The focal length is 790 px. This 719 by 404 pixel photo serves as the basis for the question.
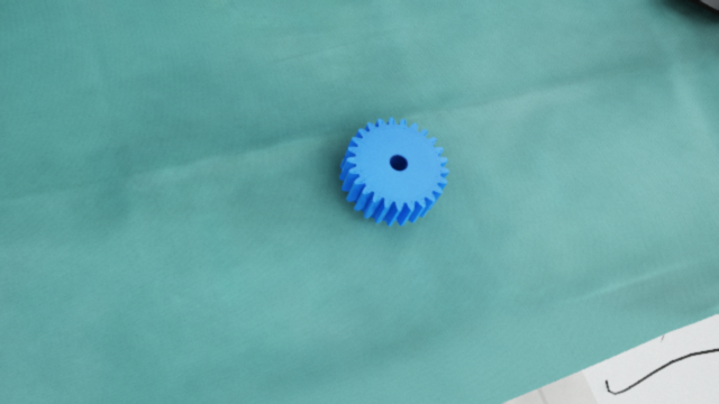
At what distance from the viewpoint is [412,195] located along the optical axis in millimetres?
595

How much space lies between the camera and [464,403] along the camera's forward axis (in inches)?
22.81

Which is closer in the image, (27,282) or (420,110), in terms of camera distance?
(27,282)

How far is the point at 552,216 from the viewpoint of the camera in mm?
669

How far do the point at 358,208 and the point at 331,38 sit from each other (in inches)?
6.92

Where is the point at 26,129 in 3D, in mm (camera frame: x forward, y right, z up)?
(598, -253, 55)

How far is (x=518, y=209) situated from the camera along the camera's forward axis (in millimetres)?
665

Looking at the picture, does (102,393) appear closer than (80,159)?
Yes

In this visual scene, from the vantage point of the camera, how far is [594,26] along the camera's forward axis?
776 millimetres

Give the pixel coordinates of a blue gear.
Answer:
(409, 177)

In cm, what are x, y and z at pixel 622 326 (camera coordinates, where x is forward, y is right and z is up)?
(63.7, 21.3, -10.0)

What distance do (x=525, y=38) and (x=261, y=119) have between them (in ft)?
0.896

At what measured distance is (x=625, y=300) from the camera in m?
0.649

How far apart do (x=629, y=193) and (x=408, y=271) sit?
224mm

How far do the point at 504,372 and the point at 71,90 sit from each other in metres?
0.402

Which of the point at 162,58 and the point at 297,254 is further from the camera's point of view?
the point at 162,58

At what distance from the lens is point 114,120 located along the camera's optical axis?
0.618 meters

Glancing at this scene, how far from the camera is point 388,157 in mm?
605
